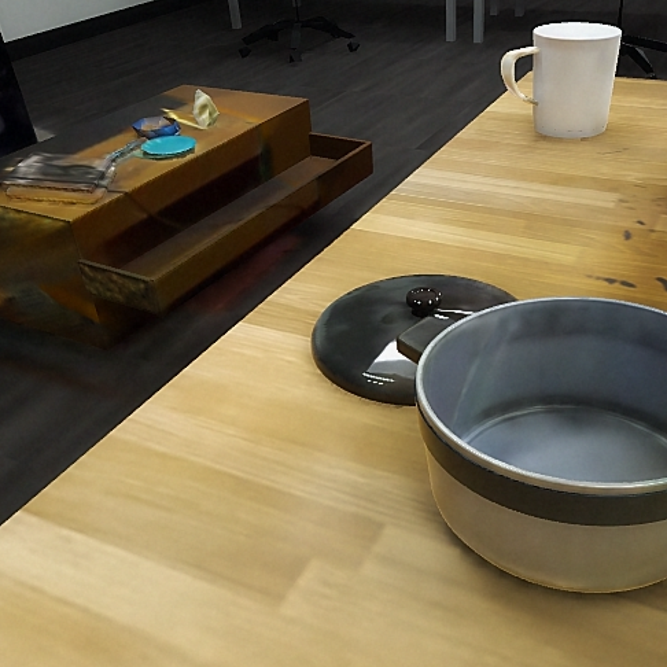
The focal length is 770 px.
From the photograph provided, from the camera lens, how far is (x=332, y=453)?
1.141 ft

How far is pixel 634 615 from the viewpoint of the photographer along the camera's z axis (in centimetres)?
26.1

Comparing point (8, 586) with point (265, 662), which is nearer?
point (265, 662)

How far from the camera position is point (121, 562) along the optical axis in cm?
30.6

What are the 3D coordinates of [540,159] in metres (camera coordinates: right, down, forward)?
(0.170, -0.143, 0.630)

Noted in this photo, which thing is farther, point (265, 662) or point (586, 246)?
point (586, 246)

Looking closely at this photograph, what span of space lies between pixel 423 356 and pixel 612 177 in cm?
36.3

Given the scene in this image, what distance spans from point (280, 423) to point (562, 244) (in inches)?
9.46

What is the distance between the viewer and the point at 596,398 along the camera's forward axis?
13.78 inches

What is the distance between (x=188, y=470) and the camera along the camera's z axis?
1.141 ft

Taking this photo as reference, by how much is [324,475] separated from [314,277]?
18.1 cm

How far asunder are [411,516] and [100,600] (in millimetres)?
121

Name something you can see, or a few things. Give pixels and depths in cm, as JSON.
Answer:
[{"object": "pot", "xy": [538, 460], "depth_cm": 32.7}, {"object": "white mug", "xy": [577, 76], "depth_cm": 63.5}]

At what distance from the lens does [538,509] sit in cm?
24.2

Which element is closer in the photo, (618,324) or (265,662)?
(265,662)

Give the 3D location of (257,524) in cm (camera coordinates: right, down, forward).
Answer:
(-3.1, 7.8, 31.5)

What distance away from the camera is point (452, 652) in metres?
0.256

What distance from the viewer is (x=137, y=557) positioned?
30.7 centimetres
